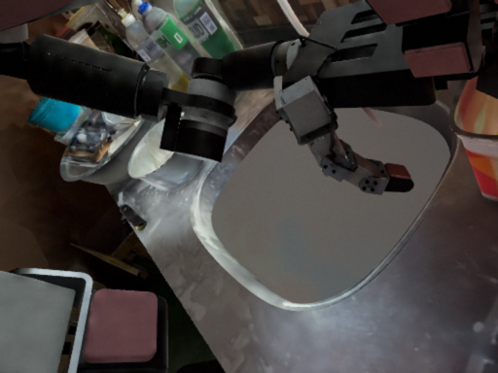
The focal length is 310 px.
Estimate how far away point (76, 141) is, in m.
0.90
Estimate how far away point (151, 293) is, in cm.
10.8
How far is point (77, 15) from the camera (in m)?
1.12
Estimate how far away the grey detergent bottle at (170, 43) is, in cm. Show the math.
Actual span ≈ 5.6 cm
Edge pixels: (163, 50), (182, 33)
Span in the image = √((182 - 163)² + (50 - 33)²) = 25 px
Distance from the camera = focal length × actual span / span in the image = 310 × 5.6 / 25 = 69.4 cm
